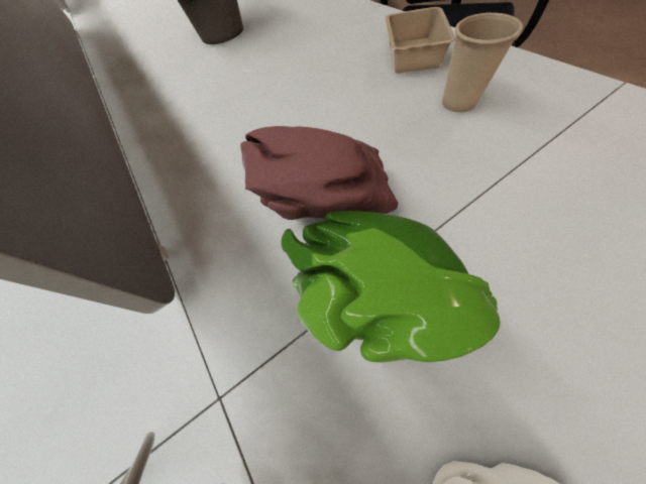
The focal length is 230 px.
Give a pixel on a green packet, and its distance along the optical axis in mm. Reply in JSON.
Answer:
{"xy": [413, 280], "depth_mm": 142}

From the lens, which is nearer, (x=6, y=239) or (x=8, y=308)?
(x=6, y=239)

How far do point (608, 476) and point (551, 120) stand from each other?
1.332 ft

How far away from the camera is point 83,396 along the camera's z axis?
0.805 feet

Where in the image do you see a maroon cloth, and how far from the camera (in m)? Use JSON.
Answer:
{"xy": [306, 190], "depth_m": 0.190}

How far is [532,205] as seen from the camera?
27.9 cm

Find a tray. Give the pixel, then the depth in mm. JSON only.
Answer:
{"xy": [410, 46], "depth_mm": 395}

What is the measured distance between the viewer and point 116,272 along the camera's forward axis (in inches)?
7.72

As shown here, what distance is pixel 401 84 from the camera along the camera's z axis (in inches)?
16.72

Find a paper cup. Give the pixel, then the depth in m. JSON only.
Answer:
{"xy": [495, 40], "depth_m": 0.278}

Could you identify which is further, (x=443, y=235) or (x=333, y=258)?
(x=443, y=235)

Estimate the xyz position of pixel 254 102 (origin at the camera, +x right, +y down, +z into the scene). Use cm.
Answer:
(-13.6, -27.8, 46.1)

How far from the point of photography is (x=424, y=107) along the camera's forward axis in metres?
0.387

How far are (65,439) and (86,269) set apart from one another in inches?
8.00

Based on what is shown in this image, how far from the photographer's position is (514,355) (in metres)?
0.213

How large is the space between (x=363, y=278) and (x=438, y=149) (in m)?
0.286

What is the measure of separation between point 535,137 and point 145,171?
61.5cm

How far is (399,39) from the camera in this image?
1.593 ft

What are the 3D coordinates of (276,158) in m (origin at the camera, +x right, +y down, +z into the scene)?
(-0.043, -0.075, 0.208)

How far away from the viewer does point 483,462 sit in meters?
0.183

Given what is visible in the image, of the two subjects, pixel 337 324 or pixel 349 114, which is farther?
pixel 349 114
